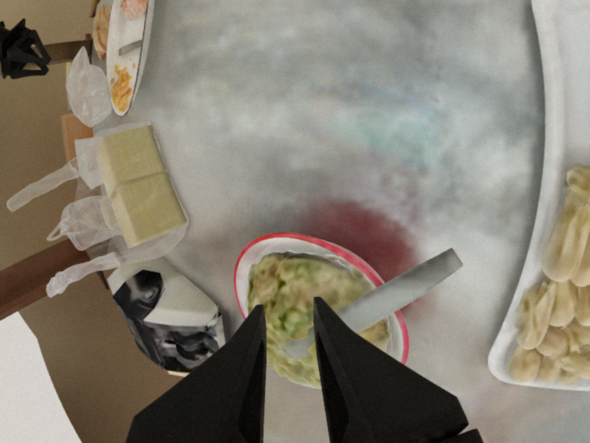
what is distance of the orange corn filling seen at (123, 101) to the camera
I need it in centimetres. No need to be exact.
Answer: Roughly 35 cm.
What is the true 3D distance from the dumpling seen at (565, 260) to the grey utensil seen at (415, 277) in centimetres? No need to be exact.
Answer: Roughly 10 cm.
In this picture, how far from the camera is the grey utensil seen at (415, 277) in centimetres? No need to be exact.
Answer: Roughly 13 cm.
What is the true 3D distance from the spot at pixel (292, 392) to the orange corn filling seen at (123, 101) in centimetres? No need to be exact.
Answer: Roughly 51 cm.
